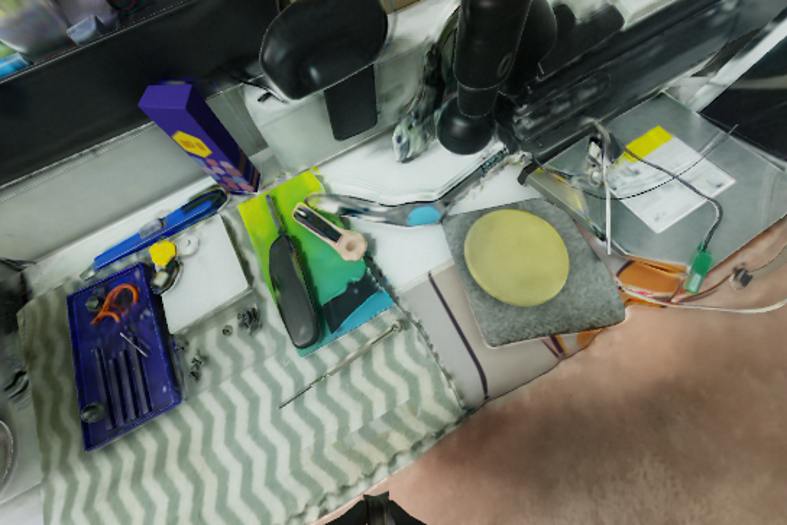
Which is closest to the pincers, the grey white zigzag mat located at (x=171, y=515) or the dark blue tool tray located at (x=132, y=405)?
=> grey white zigzag mat
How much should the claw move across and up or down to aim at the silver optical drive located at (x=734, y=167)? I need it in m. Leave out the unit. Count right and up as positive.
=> (+0.259, +0.202)
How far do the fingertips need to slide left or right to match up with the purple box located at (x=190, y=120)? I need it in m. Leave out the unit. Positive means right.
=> -0.124
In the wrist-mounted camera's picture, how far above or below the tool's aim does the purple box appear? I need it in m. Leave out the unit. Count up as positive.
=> +0.223
